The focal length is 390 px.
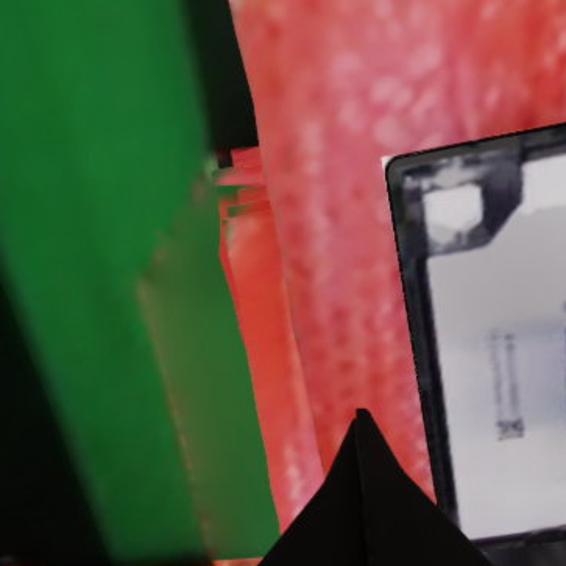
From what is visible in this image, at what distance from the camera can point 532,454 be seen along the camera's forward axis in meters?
0.122

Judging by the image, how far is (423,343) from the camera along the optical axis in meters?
0.110

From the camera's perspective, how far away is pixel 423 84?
8.7cm

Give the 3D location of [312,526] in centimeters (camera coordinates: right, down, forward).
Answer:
(0.6, 3.6, 6.2)

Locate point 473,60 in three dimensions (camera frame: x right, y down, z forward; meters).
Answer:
(0.048, -0.055, 0.082)

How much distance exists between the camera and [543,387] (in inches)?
4.35

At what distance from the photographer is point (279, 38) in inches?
3.46

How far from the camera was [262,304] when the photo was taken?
133 mm

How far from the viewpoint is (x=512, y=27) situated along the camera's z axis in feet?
0.256

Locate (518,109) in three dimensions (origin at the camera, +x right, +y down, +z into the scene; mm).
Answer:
(62, -45, 85)

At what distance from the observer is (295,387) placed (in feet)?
0.468

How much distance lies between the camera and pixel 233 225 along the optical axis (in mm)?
123

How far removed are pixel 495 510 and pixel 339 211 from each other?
0.405ft
